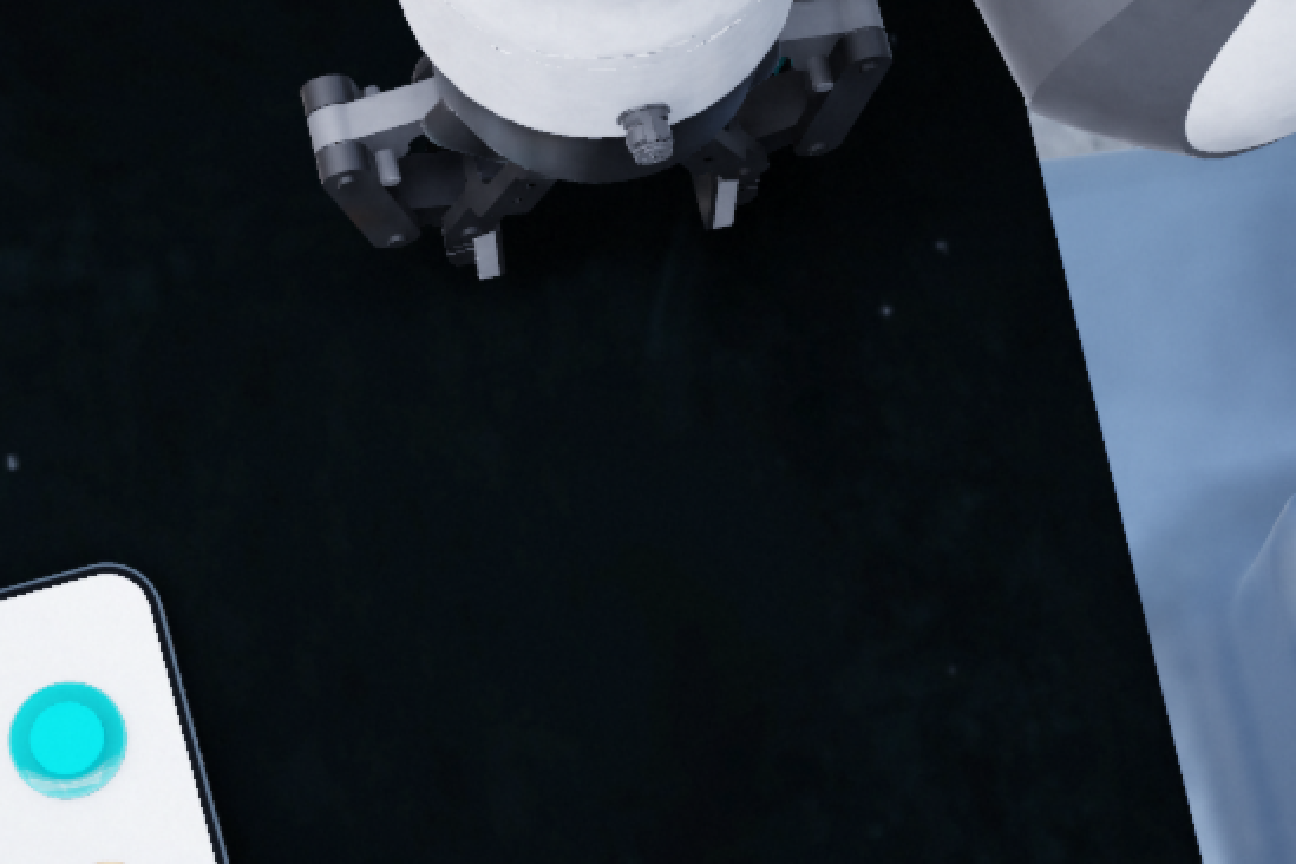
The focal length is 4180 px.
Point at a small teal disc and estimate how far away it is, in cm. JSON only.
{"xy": [62, 718], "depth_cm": 103.8}
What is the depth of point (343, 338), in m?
1.08
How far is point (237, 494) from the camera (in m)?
1.07
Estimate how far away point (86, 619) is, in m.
1.05
